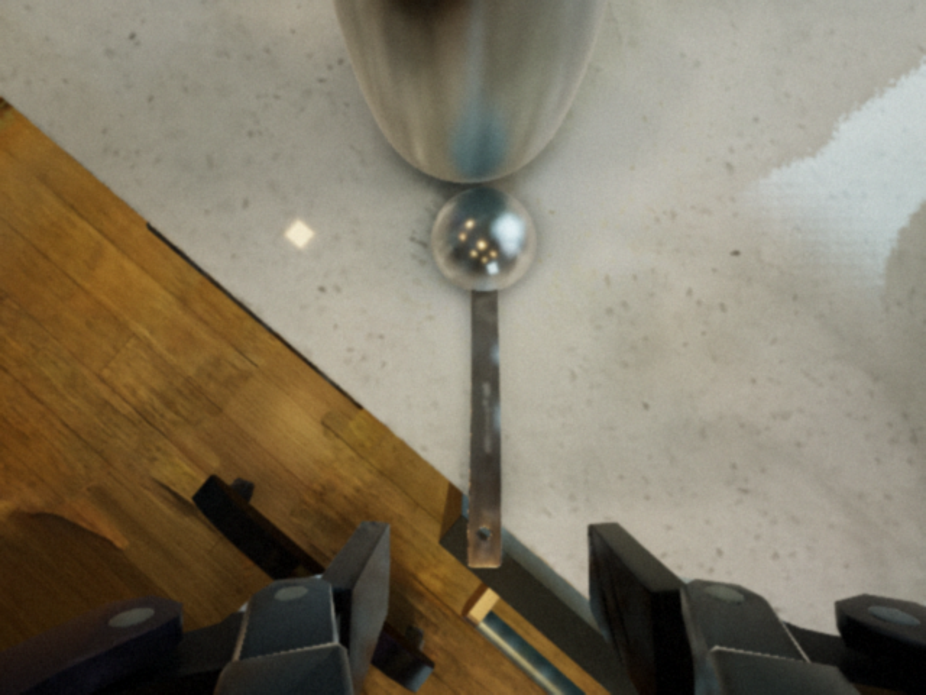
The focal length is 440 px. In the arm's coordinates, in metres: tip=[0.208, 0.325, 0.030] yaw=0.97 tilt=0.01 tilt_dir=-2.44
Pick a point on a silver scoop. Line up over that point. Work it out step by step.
Silver scoop: at (489, 255)
Where the gripper would land: (481, 496)
Gap right in the picture ≈ 0.004 m
Gap up in the picture ≈ 0.092 m
Picture right, in the arm's axes = (cos(yaw), sin(yaw)) = (cos(0.97), sin(0.97)) = (0.565, 0.825)
Picture up, in the arm's axes = (-sin(yaw), cos(yaw)) = (-0.825, 0.565)
Move = gap right × picture right + gap up × picture up = 0.004 × (0.565, 0.825) + 0.092 × (-0.825, 0.565) = (-0.074, 0.055) m
Target = tip + move = (0.208, 0.325) + (-0.074, 0.055) = (0.134, 0.380) m
Length of the move = √((-0.074)² + 0.055²) = 0.092 m
Lined up already (within 0.02 m)? 0.092 ≥ 0.02, so no
